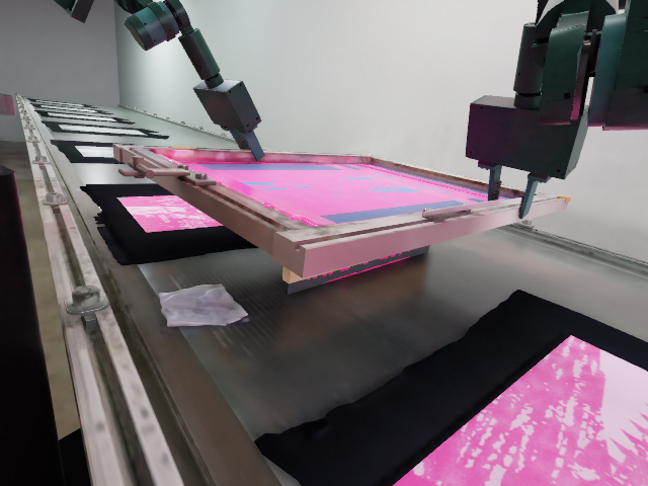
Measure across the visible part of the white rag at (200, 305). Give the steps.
True span ≈ 10.8 cm
Edges: (162, 308), (238, 303)
Apparent span = √((238 - 162)² + (308 - 303)²) = 76 px
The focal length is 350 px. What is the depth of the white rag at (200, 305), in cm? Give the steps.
Distance from the camera = focal length · true span / apparent span = 350 · 10.8 / 76 = 49.7 cm
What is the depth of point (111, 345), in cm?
38.4
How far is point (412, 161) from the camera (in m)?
1.789
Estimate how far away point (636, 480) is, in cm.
34.4
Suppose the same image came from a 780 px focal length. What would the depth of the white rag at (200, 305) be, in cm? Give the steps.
Distance from the camera = focal length · true span / apparent span = 780 · 10.8 / 76 = 110.8 cm
